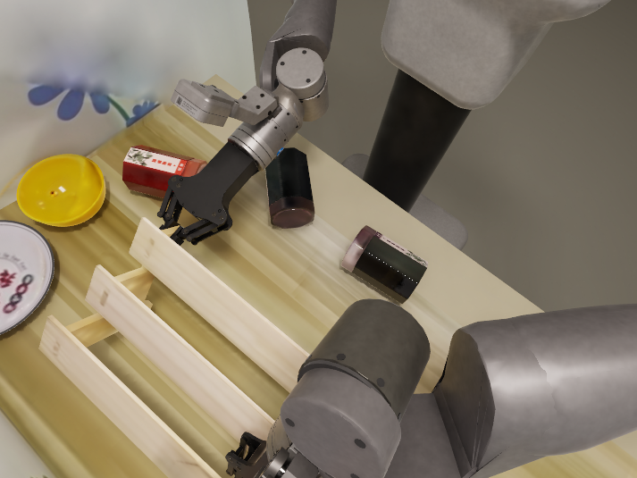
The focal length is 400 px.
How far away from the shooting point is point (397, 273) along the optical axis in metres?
0.572

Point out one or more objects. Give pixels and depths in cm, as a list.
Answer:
- dark jam jar (291, 171): 62.6 cm
- yellow bowl (46, 200): 63.7 cm
- red jam jar (146, 164): 61.1 cm
- wooden tiered shelf (137, 424): 40.5 cm

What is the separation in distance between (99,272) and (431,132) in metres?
0.497

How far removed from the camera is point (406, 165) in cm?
70.7

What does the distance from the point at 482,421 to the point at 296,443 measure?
0.304ft

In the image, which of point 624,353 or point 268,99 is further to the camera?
point 268,99

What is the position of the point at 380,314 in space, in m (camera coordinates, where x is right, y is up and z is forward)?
(0.034, -0.041, 0.217)

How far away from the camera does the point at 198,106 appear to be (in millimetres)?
364

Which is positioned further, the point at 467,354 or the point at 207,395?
the point at 207,395

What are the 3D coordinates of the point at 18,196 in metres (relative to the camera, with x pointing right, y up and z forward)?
(-0.442, 0.063, 0.594)

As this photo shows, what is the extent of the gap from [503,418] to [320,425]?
8.2 cm

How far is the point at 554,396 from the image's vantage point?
0.174 metres

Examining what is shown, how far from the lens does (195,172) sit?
0.611 metres

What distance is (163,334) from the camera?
1.377 feet

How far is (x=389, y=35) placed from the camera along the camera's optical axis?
51.9 cm

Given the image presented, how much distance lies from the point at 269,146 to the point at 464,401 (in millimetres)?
365

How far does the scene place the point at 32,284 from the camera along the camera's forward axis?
0.583 m

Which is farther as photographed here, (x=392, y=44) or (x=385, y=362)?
(x=392, y=44)
